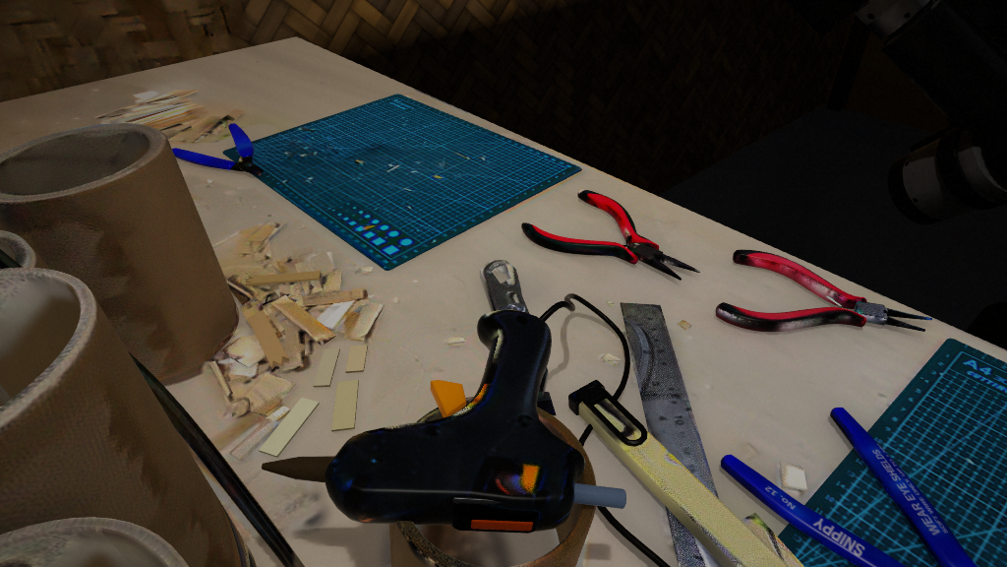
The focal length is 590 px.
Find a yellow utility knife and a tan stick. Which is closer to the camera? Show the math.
Yellow utility knife: at (688, 508), depth ≈ 26.6 cm
Tan stick: at (347, 398), depth ≈ 34.1 cm
Compare the depths: 26.6 < 34.1
Closer: yellow utility knife
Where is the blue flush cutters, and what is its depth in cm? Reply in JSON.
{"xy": [918, 506], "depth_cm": 26.9}
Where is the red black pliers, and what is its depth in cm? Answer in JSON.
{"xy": [562, 244], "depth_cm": 44.6}
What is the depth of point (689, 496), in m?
0.271
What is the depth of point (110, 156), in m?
0.353
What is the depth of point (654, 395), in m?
0.335
